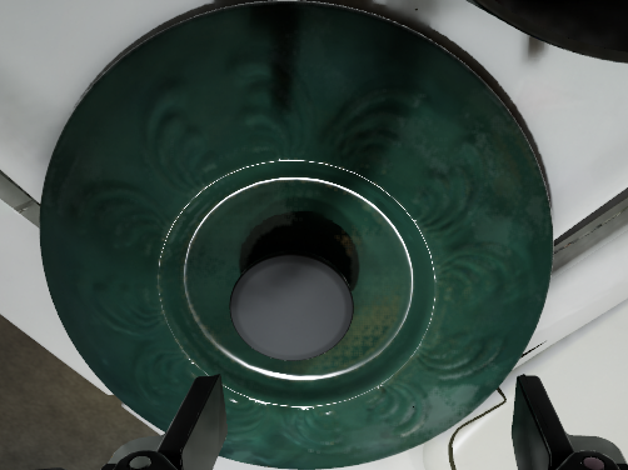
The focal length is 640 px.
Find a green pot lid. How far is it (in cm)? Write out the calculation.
Location: (259, 175)
Edges: (62, 130), (531, 338)
Span in pixels = sqrt((531 - 62)^2 + (338 - 130)^2) = 513 px
Real span: about 23.5 cm
Depth = focal length * real span / span in pixels = 640 * 23.5 / 513 = 29.3 cm
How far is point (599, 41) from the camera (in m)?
0.179
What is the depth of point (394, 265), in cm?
29.3
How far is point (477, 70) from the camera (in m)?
0.276
